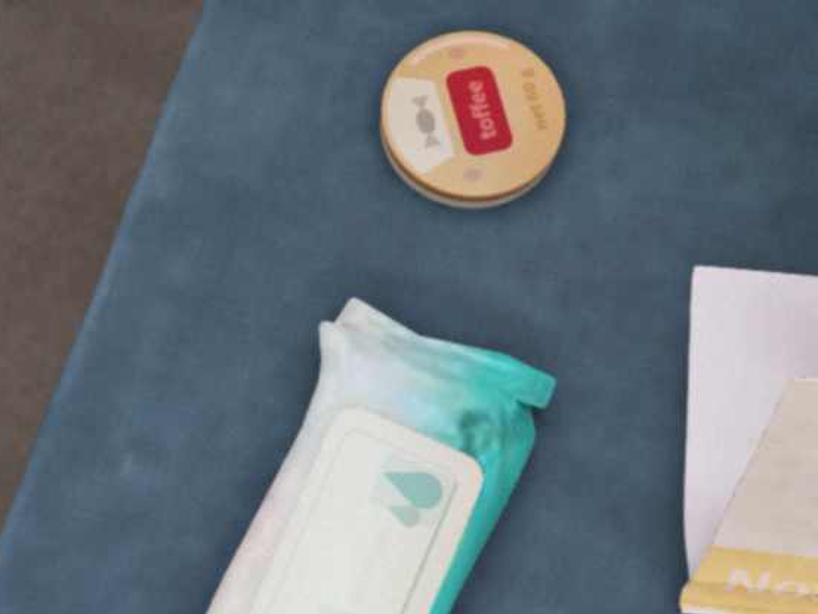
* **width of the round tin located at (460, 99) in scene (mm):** 79
